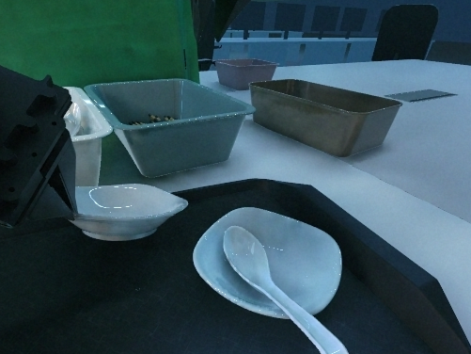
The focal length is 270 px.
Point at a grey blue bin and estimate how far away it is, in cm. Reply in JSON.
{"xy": [191, 143], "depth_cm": 41.2}
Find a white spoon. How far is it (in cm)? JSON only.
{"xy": [256, 265], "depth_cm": 25.7}
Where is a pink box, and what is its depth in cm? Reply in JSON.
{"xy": [242, 71], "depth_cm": 92.9}
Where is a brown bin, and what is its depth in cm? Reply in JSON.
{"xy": [324, 121], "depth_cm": 49.9}
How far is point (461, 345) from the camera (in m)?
0.194
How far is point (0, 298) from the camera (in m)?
0.234
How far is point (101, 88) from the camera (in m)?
0.551
